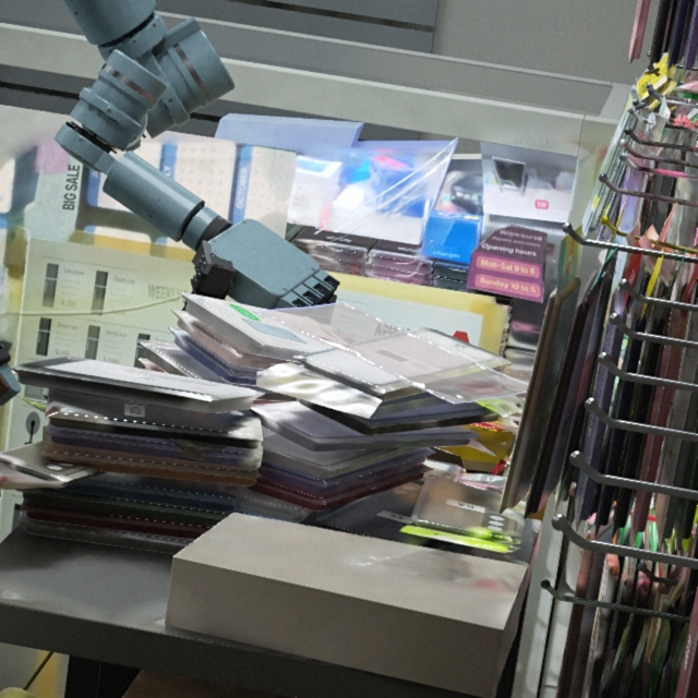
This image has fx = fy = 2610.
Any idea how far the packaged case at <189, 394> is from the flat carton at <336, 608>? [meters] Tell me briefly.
Approximately 0.24 meters.
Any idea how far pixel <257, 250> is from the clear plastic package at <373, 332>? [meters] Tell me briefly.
Approximately 0.37 meters.
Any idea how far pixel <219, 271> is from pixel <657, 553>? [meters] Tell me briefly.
Approximately 1.18 meters.
